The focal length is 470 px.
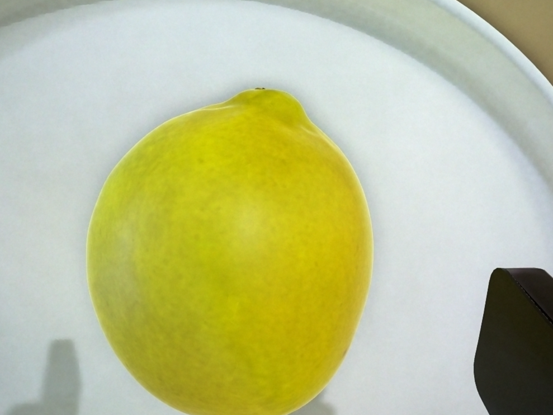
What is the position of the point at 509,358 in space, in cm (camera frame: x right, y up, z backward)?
(3.1, -2.0, -6.2)

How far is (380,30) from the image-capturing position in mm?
125

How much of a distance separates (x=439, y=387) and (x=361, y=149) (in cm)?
9.4

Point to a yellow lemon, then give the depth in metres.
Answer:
[236,221], 0.083 metres

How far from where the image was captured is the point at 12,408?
0.558 feet

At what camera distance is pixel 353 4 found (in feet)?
0.397

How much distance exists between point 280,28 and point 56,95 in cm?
6.5

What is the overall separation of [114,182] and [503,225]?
0.382 ft

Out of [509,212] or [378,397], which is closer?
[509,212]

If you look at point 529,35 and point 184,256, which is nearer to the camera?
point 184,256

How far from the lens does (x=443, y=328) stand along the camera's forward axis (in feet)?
0.525

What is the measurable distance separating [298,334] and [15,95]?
105mm

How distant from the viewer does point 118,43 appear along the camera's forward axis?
4.99 inches

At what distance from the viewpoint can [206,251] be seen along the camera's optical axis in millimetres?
83

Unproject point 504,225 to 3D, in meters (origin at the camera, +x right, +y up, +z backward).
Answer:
(0.072, -0.006, -0.147)

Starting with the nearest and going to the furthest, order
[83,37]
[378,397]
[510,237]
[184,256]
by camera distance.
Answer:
[184,256]
[83,37]
[510,237]
[378,397]

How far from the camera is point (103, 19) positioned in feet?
0.409

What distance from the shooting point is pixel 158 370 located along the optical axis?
3.61 inches
